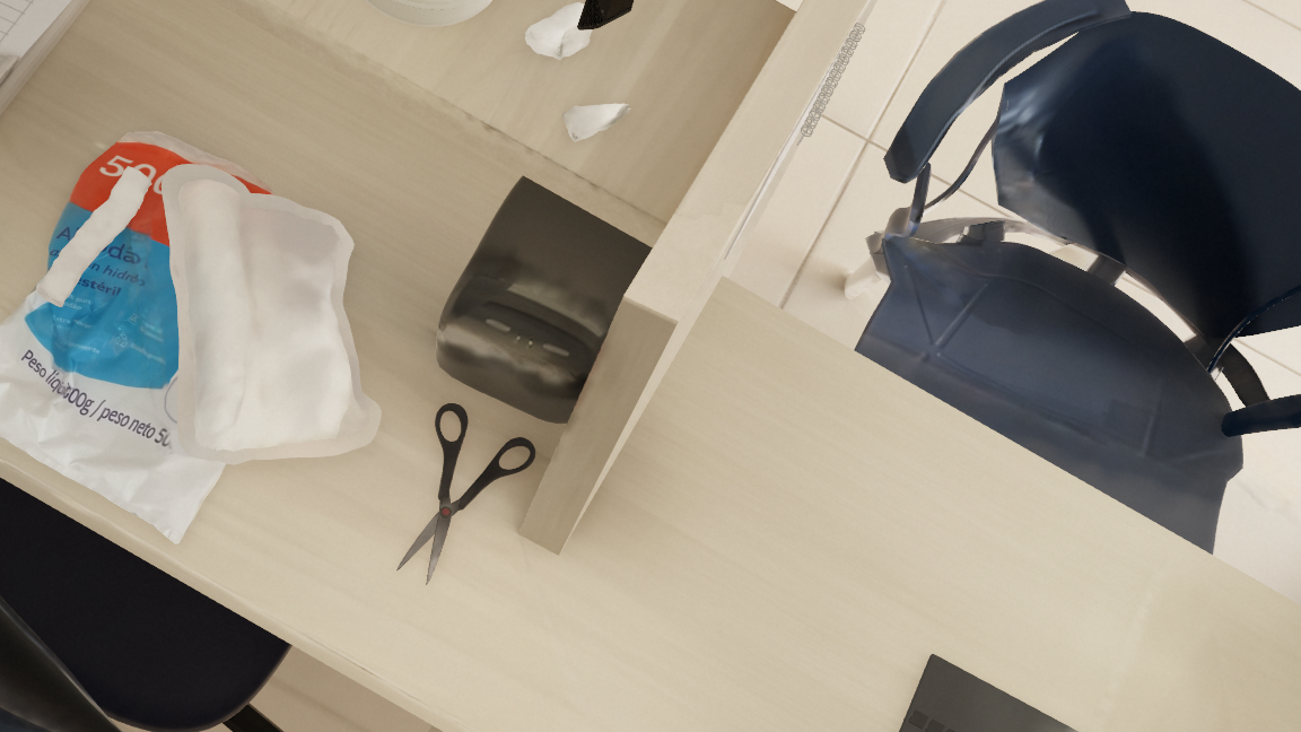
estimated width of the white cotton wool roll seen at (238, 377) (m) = 0.14
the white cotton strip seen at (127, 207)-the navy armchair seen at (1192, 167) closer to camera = white cotton strip
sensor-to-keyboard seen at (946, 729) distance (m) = 1.85
